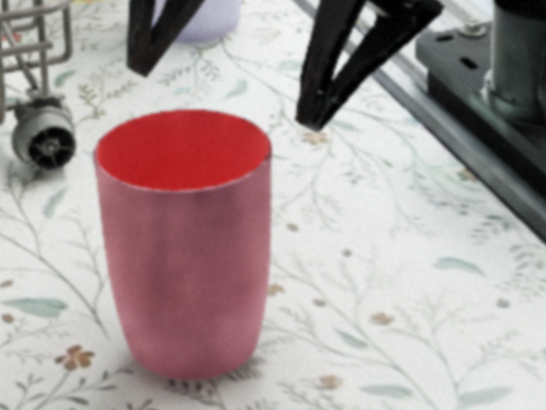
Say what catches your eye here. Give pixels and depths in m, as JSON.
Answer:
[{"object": "wire dish rack", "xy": [39, 142], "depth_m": 1.070}, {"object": "cup", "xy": [204, 303], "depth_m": 0.876}]

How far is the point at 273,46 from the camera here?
3.986 ft

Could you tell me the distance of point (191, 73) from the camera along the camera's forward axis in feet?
3.89

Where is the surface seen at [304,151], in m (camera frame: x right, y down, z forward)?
(0.017, -0.029, 1.096)

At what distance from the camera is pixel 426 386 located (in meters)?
0.90

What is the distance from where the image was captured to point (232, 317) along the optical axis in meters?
0.89

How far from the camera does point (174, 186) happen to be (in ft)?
3.05

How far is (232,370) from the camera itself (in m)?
0.91

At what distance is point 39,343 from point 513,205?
0.27m

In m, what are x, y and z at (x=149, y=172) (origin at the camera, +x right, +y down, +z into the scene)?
(-0.056, -0.015, 0.921)

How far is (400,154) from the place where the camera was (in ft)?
3.57

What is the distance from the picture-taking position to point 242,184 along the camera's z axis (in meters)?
0.86
